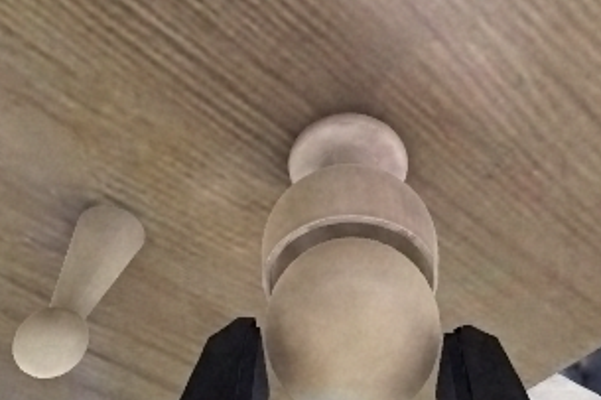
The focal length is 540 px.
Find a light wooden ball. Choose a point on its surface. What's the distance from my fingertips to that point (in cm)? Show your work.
Where the fingertips would meet: at (352, 349), depth ≈ 12.2 cm
Light wooden ball: at (371, 363), depth ≈ 10.7 cm
Forward = object depth - fingertip depth = 10.7 - 12.2 = -1.5 cm
Right of the fingertips ≈ 0.3 cm
Down from the fingertips ≈ -0.3 cm
Straight-line distance = sqrt(forward^2 + right^2 + down^2) = sqrt((-1.5)^2 + 0.3^2 + (-0.3)^2) = 1.6 cm
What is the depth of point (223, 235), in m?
0.20
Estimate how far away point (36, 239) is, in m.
0.21
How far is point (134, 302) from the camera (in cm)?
22.4
